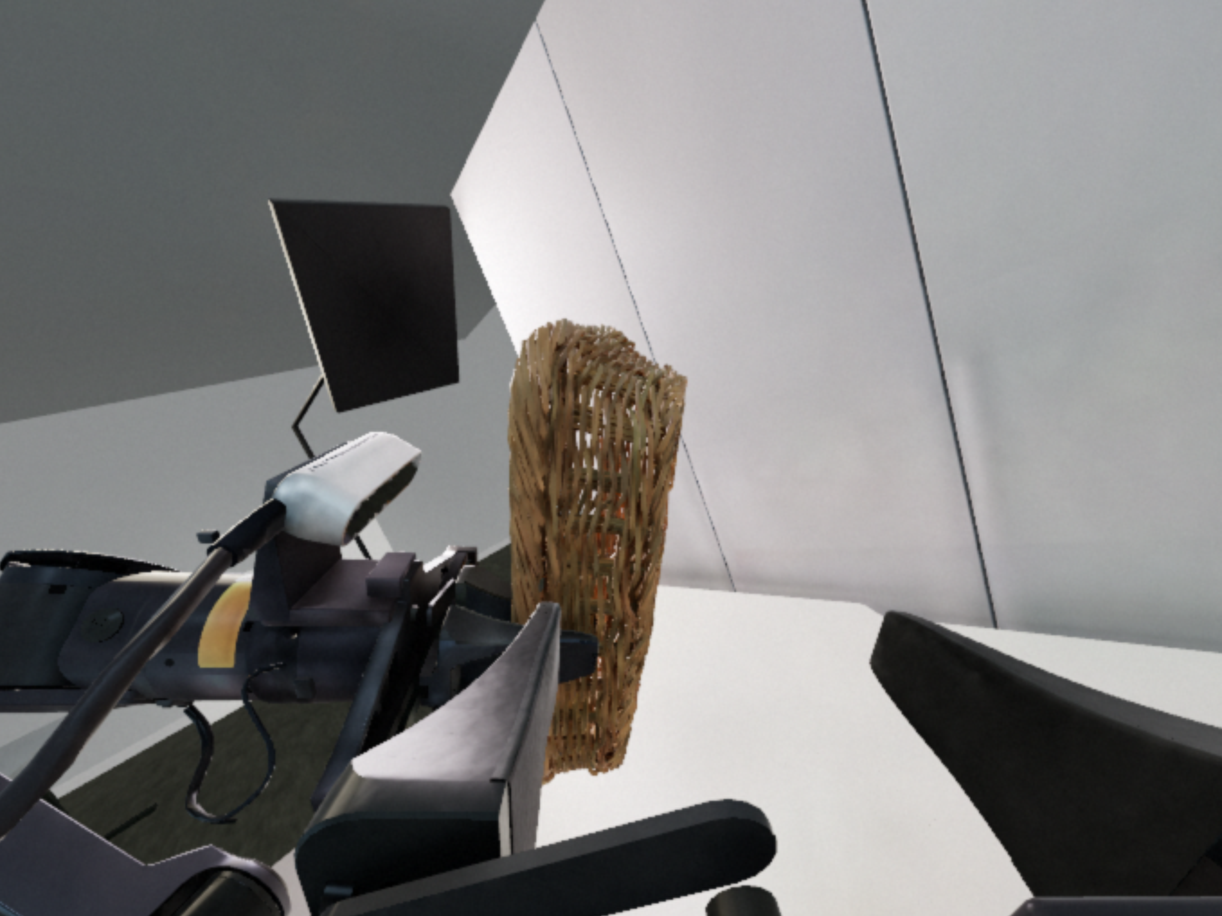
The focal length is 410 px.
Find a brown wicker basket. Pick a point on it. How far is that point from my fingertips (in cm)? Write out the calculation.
Where the fingertips would meet: at (724, 634), depth ~ 12.3 cm
Brown wicker basket: at (625, 592), depth ~ 19.7 cm
Ahead = object depth - fingertip depth = 19.7 - 12.3 = 7.4 cm
Right of the fingertips ~ -2.5 cm
Down from the fingertips ~ 0.2 cm
Total distance = sqrt(ahead**2 + right**2 + down**2) = sqrt(7.4**2 + (-2.5)**2 + 0.2**2) = 7.8 cm
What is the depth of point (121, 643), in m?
0.163
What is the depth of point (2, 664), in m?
0.154
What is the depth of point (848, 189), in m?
0.471
